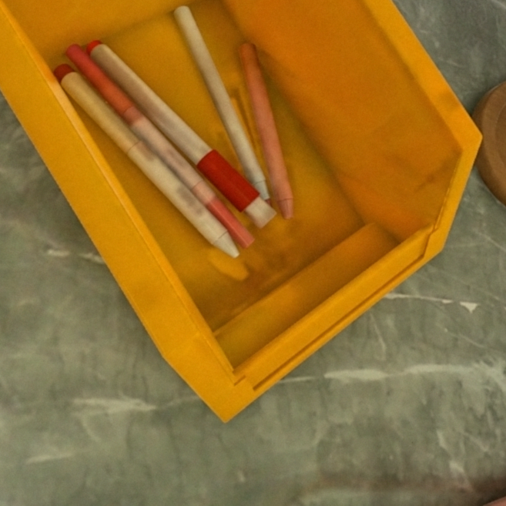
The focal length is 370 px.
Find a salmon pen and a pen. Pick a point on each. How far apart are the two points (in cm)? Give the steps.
Salmon pen: pixel (274, 145), depth ≈ 17.9 cm
Pen: pixel (145, 131), depth ≈ 16.5 cm
Difference in the image plane ≈ 5.9 cm
Depth difference = 17.9 - 16.5 = 1.4 cm
Total distance = √(difference in the image plane² + depth difference²) = √(5.9² + 1.4²) = 6.1 cm
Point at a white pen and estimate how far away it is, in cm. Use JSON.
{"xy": [192, 33], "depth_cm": 18.0}
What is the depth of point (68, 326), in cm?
15.6
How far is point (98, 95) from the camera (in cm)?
16.6
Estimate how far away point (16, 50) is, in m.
0.094
